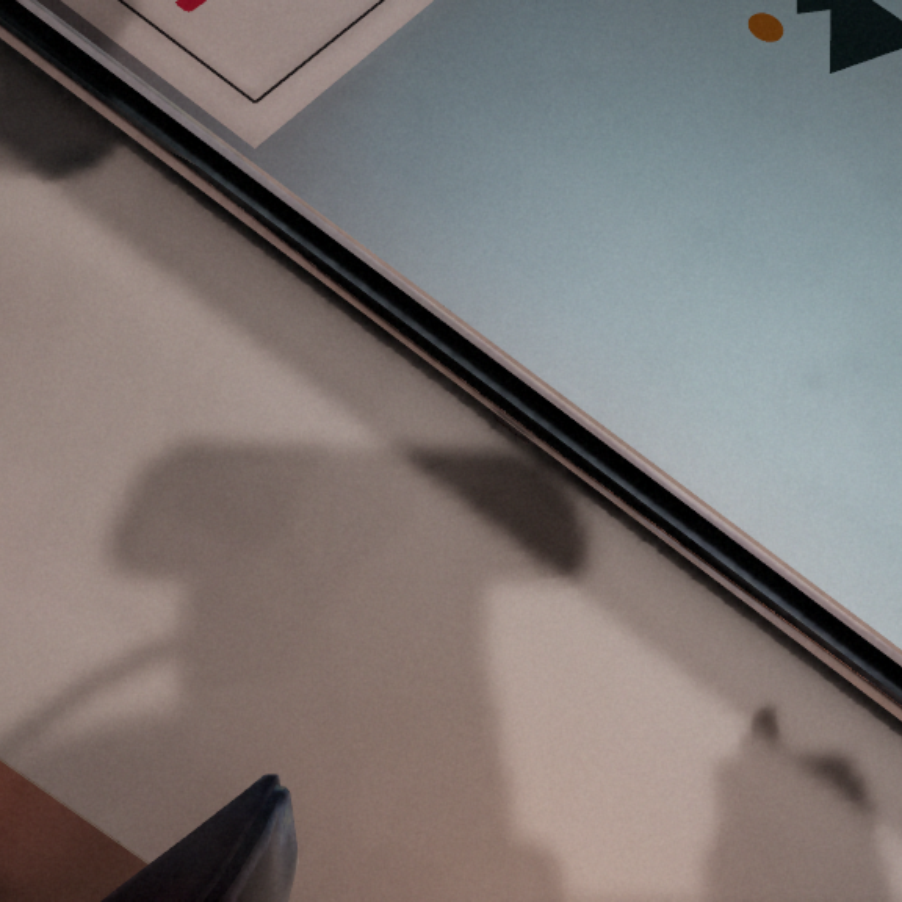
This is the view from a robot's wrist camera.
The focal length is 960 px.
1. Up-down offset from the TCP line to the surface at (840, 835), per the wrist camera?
Down by 5.5 cm.
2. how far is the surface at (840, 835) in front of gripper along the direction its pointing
Approx. 6.6 cm.
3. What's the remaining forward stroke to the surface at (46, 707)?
Approx. 6.2 cm.
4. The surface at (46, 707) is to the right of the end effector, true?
No.
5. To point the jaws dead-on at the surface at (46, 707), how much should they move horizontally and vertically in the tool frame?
Left by 10.4 cm / down by 2.5 cm.
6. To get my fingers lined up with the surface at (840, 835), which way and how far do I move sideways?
Right by 3.7 cm.
